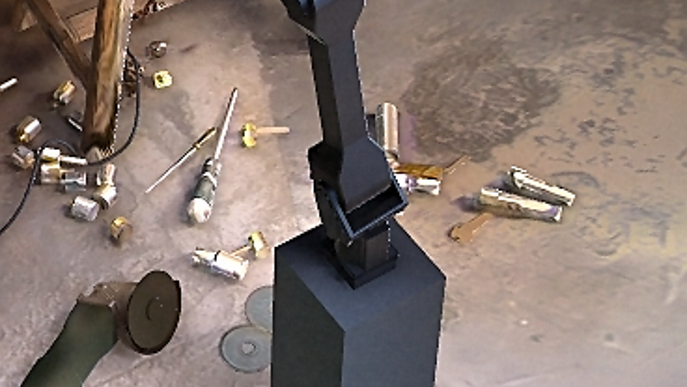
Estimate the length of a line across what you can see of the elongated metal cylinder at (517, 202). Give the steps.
Actual span ≈ 11.4 cm
Endpoints: (480, 193), (559, 213)
Span in pixels = √((559 − 480)² + (213 − 193)²) = 81 px
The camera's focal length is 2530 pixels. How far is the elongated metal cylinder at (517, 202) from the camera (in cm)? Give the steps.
Depth = focal length × actual span ÷ span in pixels = 2530 × 11.4 ÷ 81 = 356.1 cm
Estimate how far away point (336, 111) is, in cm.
270.1
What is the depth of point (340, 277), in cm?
285.2
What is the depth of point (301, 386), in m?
2.987
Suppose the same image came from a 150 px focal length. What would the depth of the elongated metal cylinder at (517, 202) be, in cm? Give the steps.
Depth = focal length × actual span ÷ span in pixels = 150 × 11.4 ÷ 81 = 21.1 cm
